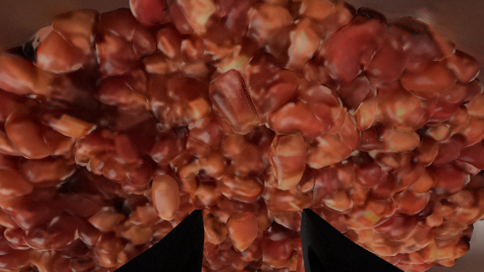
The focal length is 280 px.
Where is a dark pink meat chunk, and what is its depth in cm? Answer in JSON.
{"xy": [228, 91], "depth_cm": 15.0}
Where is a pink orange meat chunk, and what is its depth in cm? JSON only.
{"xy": [292, 154], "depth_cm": 16.7}
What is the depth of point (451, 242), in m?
0.221
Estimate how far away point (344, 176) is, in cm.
18.1
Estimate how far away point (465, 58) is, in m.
0.142
